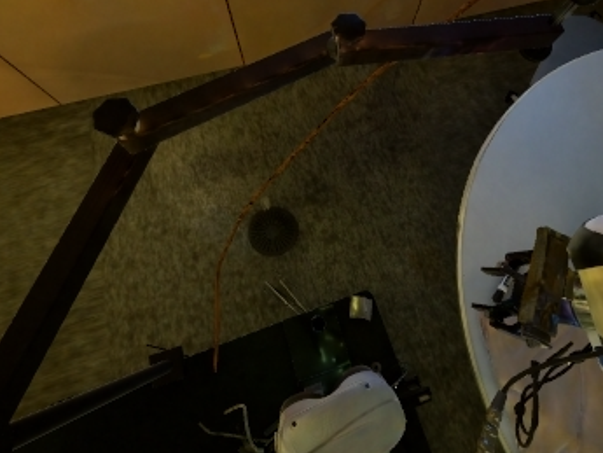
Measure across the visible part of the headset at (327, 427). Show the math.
Actual span ≈ 15.5 cm
Endpoints: (279, 419), (399, 440)
Span in the image = √((399 - 279)² + (440 - 419)²) = 122 px
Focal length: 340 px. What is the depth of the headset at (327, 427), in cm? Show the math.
Distance = focal length · actual span / span in the image = 340 · 15.5 / 122 = 43.2 cm
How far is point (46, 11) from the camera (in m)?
1.193
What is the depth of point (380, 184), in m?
1.537
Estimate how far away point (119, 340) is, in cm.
130.7
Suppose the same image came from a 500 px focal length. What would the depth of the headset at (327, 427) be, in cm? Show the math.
Distance = focal length · actual span / span in the image = 500 · 15.5 / 122 = 63.5 cm
